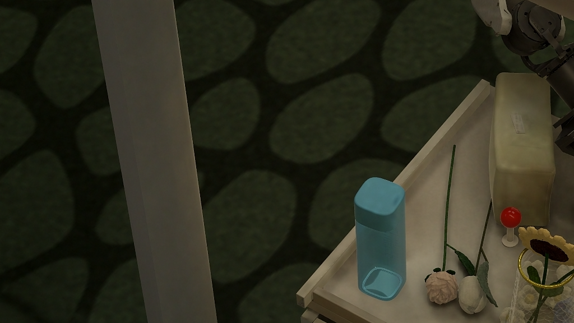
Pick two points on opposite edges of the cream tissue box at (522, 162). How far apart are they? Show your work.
Actual size ≈ 22.2 cm
Opposite edges: (522, 72), (522, 225)
Size in the image = 225 − 72 = 153 px
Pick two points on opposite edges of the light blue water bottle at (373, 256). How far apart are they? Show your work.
Actual size ≈ 7.0 cm
Opposite edges: (356, 258), (405, 255)
Size in the image = √((405 − 356)² + (258 − 255)²) = 49 px
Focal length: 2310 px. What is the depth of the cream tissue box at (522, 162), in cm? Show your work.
Distance = focal length × actual size ÷ size in the image = 2310 × 22.2 ÷ 153 = 335.2 cm
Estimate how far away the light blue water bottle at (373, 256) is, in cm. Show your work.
Distance = focal length × actual size ÷ size in the image = 2310 × 7.0 ÷ 49 = 330.0 cm
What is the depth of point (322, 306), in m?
3.273
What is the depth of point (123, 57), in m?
2.887
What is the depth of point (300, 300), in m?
3.263
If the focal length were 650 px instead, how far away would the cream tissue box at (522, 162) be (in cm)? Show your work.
Distance = focal length × actual size ÷ size in the image = 650 × 22.2 ÷ 153 = 94.3 cm
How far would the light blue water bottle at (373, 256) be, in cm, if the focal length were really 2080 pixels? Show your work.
Distance = focal length × actual size ÷ size in the image = 2080 × 7.0 ÷ 49 = 297.1 cm
